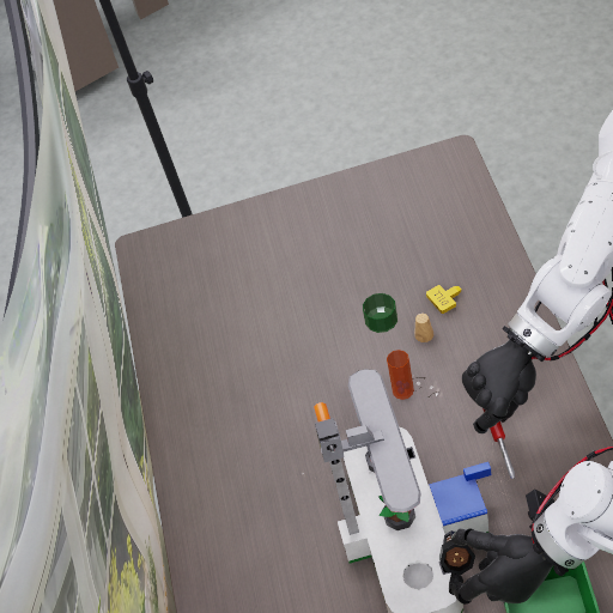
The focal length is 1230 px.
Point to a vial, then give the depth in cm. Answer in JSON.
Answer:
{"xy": [398, 363], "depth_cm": 202.0}

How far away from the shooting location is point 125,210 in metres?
3.47

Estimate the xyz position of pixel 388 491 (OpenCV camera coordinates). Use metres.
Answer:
(0.108, 0.243, 1.608)

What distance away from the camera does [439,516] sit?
1824mm

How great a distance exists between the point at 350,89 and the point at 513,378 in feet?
6.50

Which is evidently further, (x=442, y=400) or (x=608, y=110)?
(x=608, y=110)

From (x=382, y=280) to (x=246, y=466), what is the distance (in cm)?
43.5

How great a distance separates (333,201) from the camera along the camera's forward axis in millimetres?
2346

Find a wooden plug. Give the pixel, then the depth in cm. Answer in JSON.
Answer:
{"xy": [424, 323], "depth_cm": 207.5}

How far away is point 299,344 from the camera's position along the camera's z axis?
84.59 inches

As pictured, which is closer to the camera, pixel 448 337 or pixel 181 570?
pixel 181 570

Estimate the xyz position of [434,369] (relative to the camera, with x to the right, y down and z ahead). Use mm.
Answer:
(215, 106, 2072)

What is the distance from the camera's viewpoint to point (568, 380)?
6.618 ft

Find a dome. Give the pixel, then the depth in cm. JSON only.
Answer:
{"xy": [374, 311], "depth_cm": 215.9}

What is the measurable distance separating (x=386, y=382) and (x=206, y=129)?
5.693ft

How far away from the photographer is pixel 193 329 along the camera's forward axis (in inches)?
86.85

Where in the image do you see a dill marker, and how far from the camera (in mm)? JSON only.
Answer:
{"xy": [442, 297], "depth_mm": 2150}

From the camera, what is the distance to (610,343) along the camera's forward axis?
2937mm

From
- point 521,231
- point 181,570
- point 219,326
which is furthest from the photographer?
point 521,231

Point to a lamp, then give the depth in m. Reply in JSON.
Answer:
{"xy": [390, 451], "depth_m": 1.645}

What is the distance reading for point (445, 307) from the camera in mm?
2135

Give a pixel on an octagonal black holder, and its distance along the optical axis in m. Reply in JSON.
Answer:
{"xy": [472, 554], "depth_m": 1.694}

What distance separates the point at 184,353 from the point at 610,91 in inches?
71.18
